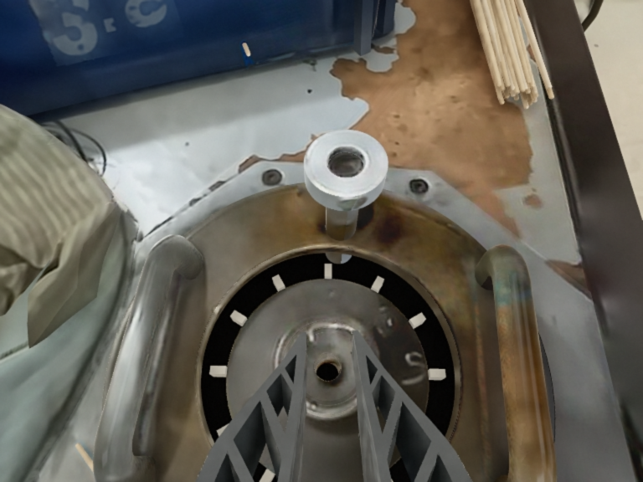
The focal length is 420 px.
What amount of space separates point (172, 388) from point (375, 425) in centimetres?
14.8

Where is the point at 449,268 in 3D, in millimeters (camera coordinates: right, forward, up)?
(70, 229, -15)

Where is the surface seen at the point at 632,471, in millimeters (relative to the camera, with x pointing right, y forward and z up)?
(160, 214, -119)

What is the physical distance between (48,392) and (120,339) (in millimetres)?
54

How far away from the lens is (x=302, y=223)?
243 mm

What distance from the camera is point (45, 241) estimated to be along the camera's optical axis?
0.862 ft

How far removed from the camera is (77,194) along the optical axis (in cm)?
26.8

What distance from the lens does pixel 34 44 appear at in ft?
0.94

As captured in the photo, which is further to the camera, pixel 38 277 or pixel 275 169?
pixel 275 169

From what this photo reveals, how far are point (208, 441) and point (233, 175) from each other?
0.18 m

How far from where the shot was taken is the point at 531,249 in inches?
10.75

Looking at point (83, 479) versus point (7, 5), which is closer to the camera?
point (83, 479)

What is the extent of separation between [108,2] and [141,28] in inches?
1.04

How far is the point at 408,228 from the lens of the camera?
241 millimetres

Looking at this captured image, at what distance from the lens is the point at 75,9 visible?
27.8cm

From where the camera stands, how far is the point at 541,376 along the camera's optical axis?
0.17 m

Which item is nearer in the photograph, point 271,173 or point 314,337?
point 314,337
